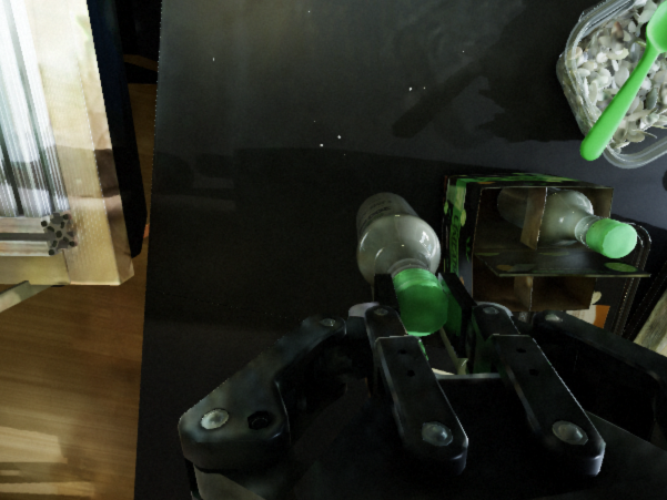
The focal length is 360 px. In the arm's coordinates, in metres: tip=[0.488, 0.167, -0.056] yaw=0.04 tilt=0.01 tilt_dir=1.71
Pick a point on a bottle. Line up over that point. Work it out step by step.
Bottle: pixel (408, 236)
Spot straight below the gripper: (408, 280)
Offset right in the image: about 0.004 m
Offset up in the image: about 0.017 m
Image right, in the arm's axes = (cos(yaw), sin(yaw)) = (cos(0.04), sin(0.04)) = (0.999, 0.040)
Image up, in the arm's axes = (-sin(yaw), cos(yaw)) = (-0.040, 0.999)
Move = offset right * image right + offset up * image up = 0.004 * (0.999, 0.040) + 0.017 * (-0.040, 0.999) = (0.003, 0.017) m
New position = tip + move = (0.488, 0.167) + (0.003, 0.017) = (0.491, 0.184) m
Length of the move = sqrt(0.003^2 + 0.017^2) = 0.017 m
Lined up already (within 0.02 m)? 0.017 < 0.02, so yes
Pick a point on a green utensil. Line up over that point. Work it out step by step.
Green utensil: pixel (664, 31)
Spot straight below the gripper: (408, 280)
Offset right in the image: about 0.252 m
Offset up in the image: about 0.153 m
Image right, in the arm's axes = (cos(yaw), sin(yaw)) = (cos(0.04), sin(0.04)) = (0.999, 0.040)
Image up, in the arm's axes = (-sin(yaw), cos(yaw)) = (-0.040, 0.999)
Move = offset right * image right + offset up * image up = 0.252 * (0.999, 0.040) + 0.153 * (-0.040, 0.999) = (0.246, 0.163) m
New position = tip + move = (0.488, 0.167) + (0.246, 0.163) = (0.734, 0.330) m
Length of the move = sqrt(0.246^2 + 0.163^2) = 0.295 m
Lined up already (within 0.02 m)? 0.295 >= 0.02, so no
